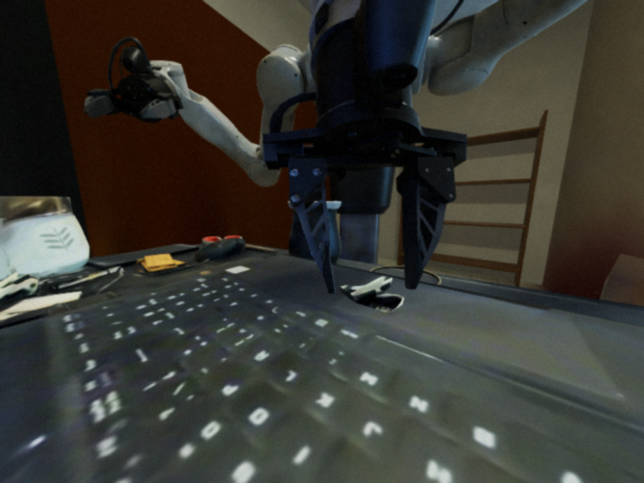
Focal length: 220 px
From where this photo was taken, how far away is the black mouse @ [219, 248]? It's 36.4 centimetres away.
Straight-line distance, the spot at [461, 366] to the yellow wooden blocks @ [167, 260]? Around 39.3 centimetres, point to point.
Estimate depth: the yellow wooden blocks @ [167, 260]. 34.5 centimetres or so.
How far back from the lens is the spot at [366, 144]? 15.2 centimetres.
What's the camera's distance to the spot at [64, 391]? Depth: 8.5 centimetres.
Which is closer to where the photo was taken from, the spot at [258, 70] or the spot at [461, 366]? Closer: the spot at [461, 366]
